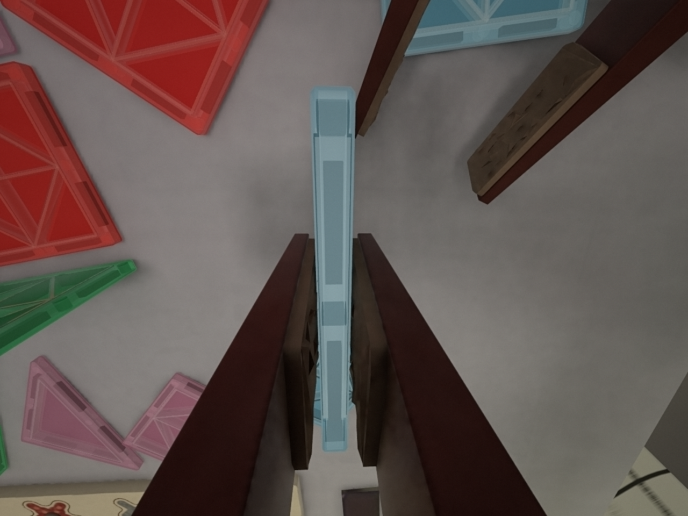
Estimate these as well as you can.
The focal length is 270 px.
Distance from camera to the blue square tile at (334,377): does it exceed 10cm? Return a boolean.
false
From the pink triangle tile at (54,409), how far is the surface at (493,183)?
roughly 26.9cm
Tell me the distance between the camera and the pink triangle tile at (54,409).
roughly 17.0cm
